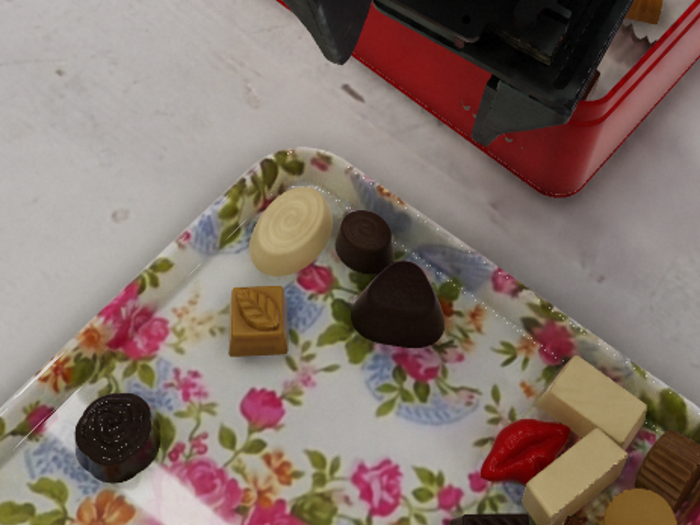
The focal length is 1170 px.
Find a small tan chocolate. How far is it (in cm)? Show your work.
Location: (254, 309)
Endpoints: (258, 286), (258, 355)
Size in the image = 355 − 286 = 69 px
Real size ≈ 2.5 cm
Distance from the camera = focal length × real size ÷ size in the image = 1170 × 2.5 ÷ 69 = 42.4 cm
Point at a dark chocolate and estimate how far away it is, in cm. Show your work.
Location: (383, 316)
Endpoints: (371, 281), (433, 343)
Size in the image = √((433 − 371)² + (343 − 281)²) = 88 px
Real size ≈ 3.3 cm
Distance from the camera = focal length × real size ÷ size in the image = 1170 × 3.3 ÷ 88 = 43.9 cm
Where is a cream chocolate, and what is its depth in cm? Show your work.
Location: (573, 407)
Endpoints: (555, 378), (634, 436)
Size in the image = √((634 − 555)² + (436 − 378)²) = 98 px
Real size ≈ 3.5 cm
Distance from the camera = focal length × real size ÷ size in the image = 1170 × 3.5 ÷ 98 = 41.8 cm
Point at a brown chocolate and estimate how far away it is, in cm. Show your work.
Location: (667, 457)
Endpoints: (656, 493), (690, 439)
Size in the image = √((690 − 656)² + (493 − 439)²) = 64 px
Real size ≈ 2.2 cm
Distance from the camera = focal length × real size ÷ size in the image = 1170 × 2.2 ÷ 64 = 40.2 cm
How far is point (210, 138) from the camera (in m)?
0.484
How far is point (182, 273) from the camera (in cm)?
43.8
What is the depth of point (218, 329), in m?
0.430
